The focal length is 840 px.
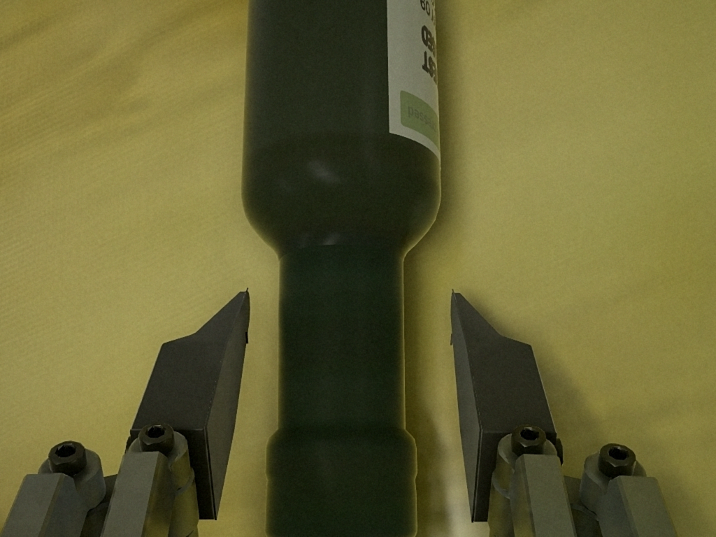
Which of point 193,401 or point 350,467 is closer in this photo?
point 193,401

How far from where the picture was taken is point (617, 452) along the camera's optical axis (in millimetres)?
127

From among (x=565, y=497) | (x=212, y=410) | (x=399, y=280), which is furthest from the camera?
(x=399, y=280)

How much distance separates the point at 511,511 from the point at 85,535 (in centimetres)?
6.5

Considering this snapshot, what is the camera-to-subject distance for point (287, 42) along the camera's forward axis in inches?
7.30

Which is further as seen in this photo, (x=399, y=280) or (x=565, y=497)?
(x=399, y=280)

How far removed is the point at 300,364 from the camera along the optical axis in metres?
0.174

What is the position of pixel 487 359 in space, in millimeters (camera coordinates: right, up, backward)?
(24, -17, -154)

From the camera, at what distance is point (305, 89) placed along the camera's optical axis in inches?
7.08

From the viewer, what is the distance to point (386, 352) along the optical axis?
6.92 inches

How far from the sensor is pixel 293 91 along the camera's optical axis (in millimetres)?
181

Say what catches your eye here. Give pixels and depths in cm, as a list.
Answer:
- dark green oil bottle [337,69]: 18.0 cm

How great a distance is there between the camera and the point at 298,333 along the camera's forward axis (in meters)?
0.176

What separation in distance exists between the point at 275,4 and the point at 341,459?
102 millimetres

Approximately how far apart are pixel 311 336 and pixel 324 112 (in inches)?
1.87

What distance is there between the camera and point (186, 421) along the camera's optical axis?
5.44 inches

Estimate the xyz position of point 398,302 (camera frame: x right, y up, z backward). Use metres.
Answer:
(0.009, -0.007, -0.183)

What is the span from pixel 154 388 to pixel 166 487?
0.028 m
